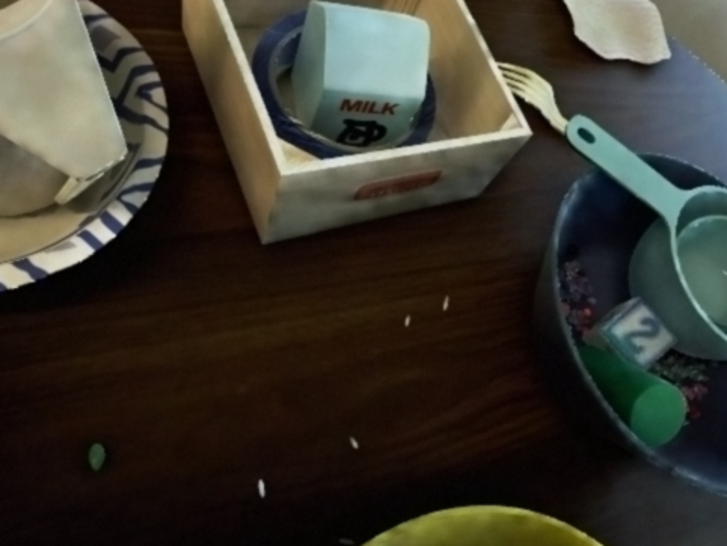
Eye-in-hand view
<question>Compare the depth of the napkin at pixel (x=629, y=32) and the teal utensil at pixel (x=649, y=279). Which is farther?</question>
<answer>The napkin</answer>
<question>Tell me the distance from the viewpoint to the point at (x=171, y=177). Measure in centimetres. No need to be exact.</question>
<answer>28 centimetres</answer>
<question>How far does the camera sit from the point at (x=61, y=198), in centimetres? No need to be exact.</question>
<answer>24 centimetres</answer>
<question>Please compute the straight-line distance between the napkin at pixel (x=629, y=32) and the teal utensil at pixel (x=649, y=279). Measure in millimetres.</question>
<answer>255 millimetres</answer>
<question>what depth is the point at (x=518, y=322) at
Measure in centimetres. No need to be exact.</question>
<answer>30 centimetres</answer>
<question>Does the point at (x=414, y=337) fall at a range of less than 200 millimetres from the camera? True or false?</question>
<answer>False</answer>
